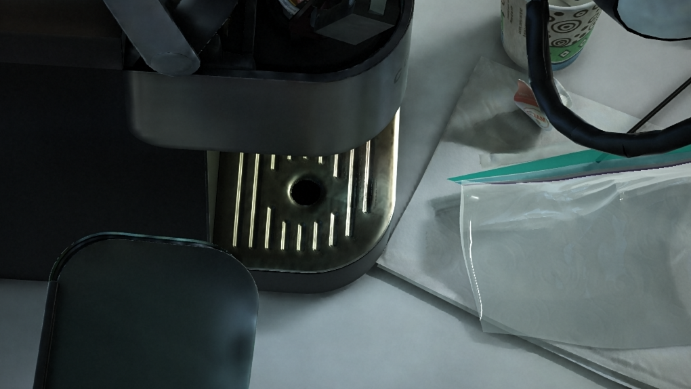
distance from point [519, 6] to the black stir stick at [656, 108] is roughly 0.14m
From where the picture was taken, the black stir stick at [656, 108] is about 1.96m away.
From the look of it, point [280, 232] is 1.87m from the camera.
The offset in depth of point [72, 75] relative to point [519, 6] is -0.25m.
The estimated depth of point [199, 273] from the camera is 1.65m.
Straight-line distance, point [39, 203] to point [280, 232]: 0.17m.
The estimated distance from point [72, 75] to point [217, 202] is 0.26m.
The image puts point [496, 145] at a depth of 1.95m.
